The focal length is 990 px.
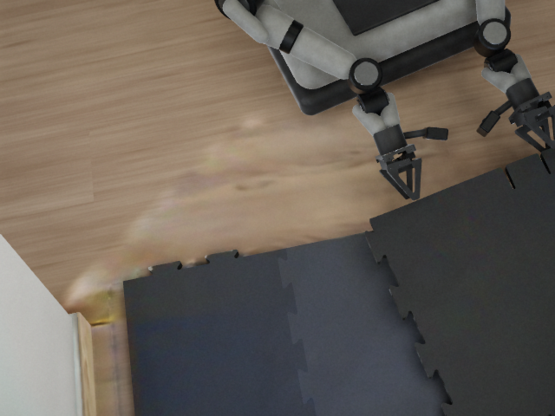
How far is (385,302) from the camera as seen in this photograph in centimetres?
189.9

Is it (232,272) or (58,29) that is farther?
(58,29)

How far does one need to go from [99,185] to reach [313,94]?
50.4 centimetres

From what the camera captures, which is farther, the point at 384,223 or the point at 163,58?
the point at 163,58

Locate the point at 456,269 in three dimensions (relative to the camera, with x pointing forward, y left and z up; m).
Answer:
(1.854, -0.335, -0.114)

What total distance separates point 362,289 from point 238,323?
0.25 metres

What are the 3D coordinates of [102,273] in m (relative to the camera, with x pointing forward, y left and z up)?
(2.038, 0.359, -0.134)

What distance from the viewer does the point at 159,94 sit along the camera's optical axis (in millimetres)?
2239

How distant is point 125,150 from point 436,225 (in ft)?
2.35

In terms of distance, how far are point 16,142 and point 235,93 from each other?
1.655ft

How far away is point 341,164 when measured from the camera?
2.08 metres

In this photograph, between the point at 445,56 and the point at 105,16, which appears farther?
the point at 105,16

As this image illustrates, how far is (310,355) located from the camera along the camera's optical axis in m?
1.87

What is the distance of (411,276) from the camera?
185.9cm

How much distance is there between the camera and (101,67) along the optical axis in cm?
230.1

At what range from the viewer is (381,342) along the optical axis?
73.24 inches

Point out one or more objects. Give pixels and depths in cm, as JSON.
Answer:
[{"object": "dark rubber tile", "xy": [213, 314], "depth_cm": 193.8}]

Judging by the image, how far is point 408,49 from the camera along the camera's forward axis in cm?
206.7
